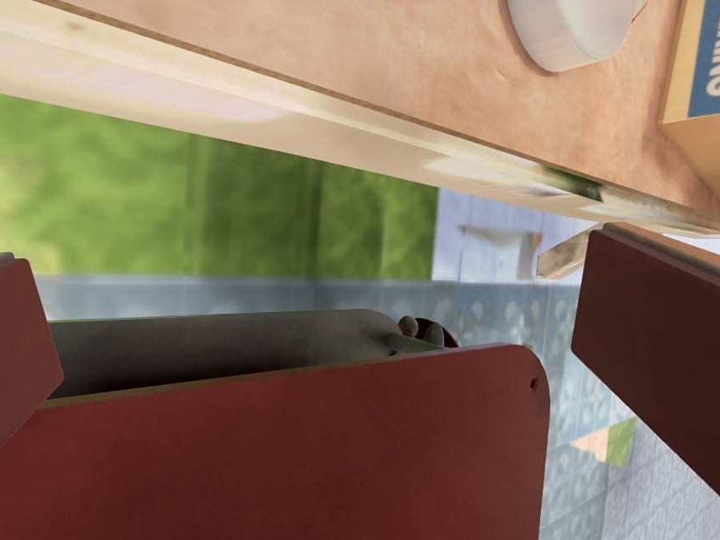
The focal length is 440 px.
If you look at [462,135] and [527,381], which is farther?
[527,381]

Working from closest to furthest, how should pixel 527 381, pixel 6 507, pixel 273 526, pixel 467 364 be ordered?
pixel 6 507, pixel 273 526, pixel 467 364, pixel 527 381

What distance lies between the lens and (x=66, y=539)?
0.17m

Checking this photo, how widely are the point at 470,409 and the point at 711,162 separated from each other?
425 mm

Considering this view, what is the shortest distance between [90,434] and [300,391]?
3.88 inches

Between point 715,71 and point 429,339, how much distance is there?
0.40 meters

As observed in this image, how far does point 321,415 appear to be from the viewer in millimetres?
246

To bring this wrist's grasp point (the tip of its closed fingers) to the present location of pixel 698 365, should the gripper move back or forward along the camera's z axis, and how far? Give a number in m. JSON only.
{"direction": "back", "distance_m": 0.021}

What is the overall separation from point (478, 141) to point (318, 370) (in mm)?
187

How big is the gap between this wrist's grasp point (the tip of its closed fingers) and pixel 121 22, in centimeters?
15.5

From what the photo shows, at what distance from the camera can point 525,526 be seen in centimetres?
40.1

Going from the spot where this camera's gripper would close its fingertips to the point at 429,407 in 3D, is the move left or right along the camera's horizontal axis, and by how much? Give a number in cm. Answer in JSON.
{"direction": "right", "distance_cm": 5.4}

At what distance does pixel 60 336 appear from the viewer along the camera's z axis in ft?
1.03

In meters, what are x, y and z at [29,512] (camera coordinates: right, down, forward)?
(-0.126, 0.092, 0.161)

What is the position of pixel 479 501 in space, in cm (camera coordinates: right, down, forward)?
(9.3, 18.3, 35.1)

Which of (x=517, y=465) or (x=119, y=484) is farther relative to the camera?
(x=517, y=465)

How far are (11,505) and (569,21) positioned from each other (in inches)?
14.59

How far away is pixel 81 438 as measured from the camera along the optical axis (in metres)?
0.17

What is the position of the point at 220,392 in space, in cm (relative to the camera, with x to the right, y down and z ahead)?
(-6.6, 5.8, 20.7)

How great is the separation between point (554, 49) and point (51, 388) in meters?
0.33

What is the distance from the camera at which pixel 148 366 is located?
1.164 feet

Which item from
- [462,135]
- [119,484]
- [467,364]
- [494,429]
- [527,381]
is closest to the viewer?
[119,484]

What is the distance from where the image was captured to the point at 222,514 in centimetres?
21.2

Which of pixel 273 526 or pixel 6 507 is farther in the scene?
pixel 273 526

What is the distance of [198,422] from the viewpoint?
201 millimetres

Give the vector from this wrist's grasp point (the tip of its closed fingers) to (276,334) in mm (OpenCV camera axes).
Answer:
(-75, 57, 353)

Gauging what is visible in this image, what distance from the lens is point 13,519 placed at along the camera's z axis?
0.16 metres
